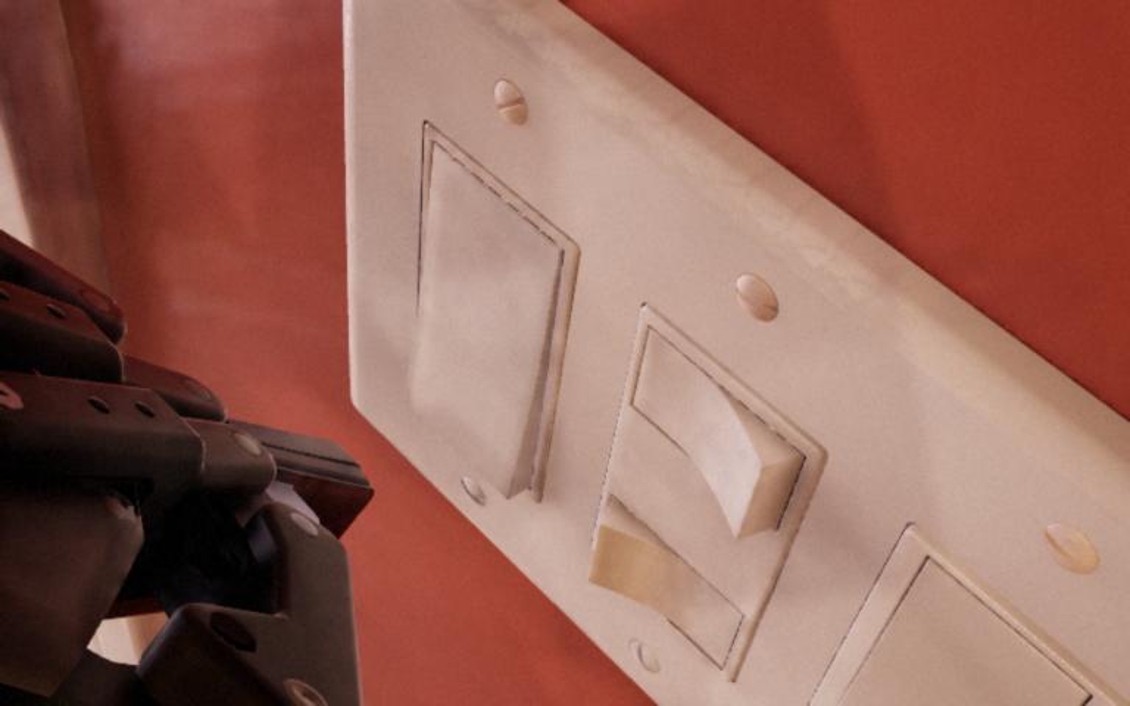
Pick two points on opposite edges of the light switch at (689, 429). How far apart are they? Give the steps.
True size ≈ 2.8 cm
Edges: (637, 385), (784, 509)
Size in the image = √((784 - 637)² + (509 - 385)²) = 192 px
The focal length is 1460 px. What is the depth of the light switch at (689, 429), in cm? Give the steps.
Depth = focal length × true size / size in the image = 1460 × 2.8 / 192 = 21.3 cm
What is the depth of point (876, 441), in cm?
17.8
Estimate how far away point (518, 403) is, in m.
0.236
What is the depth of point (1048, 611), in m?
0.170
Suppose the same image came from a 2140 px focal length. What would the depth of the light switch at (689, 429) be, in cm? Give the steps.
Depth = focal length × true size / size in the image = 2140 × 2.8 / 192 = 31.2 cm
